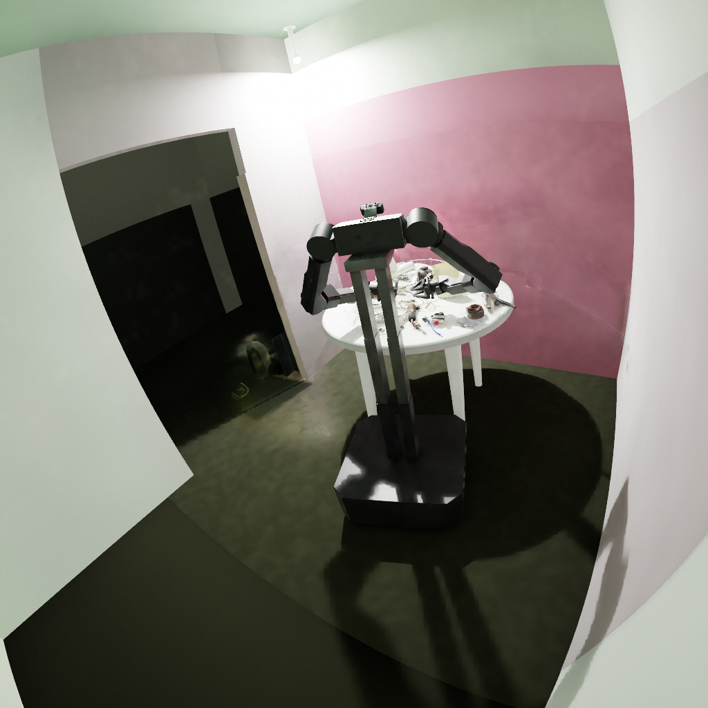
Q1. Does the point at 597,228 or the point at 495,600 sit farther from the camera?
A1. The point at 597,228

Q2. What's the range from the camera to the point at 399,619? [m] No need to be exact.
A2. 1.2 m

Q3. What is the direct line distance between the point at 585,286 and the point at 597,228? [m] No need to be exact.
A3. 0.4 m

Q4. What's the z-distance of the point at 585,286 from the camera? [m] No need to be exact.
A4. 2.0 m

